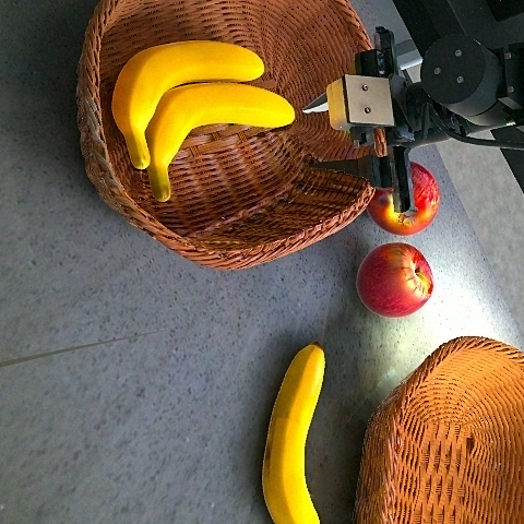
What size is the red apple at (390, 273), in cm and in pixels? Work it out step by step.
True span ~ 7.6 cm
Endpoints: (377, 246), (410, 314)
Apparent span = sqrt((410 - 377)**2 + (314 - 246)**2) = 76 px
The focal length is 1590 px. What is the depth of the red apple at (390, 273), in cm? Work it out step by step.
Depth = focal length * true span / apparent span = 1590 * 7.6 / 76 = 159.0 cm
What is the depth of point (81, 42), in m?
1.42
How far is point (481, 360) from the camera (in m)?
1.66
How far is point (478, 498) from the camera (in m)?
1.69
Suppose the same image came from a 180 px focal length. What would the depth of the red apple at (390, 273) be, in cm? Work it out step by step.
Depth = focal length * true span / apparent span = 180 * 7.6 / 76 = 18.0 cm
